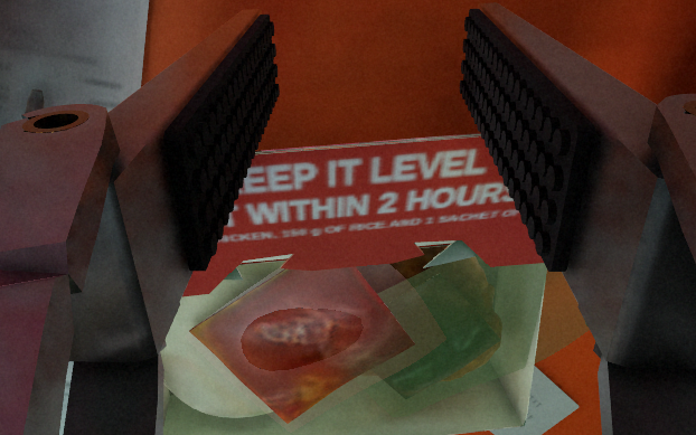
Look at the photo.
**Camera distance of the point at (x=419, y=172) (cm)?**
The depth is 12.2 centimetres.

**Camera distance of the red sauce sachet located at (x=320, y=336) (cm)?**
The depth is 23.6 centimetres.

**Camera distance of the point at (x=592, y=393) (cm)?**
The depth is 34.0 centimetres.

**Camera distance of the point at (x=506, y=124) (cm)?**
The depth is 9.4 centimetres.

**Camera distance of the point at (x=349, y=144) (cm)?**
The depth is 11.4 centimetres.

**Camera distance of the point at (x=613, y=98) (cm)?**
The depth is 6.8 centimetres.

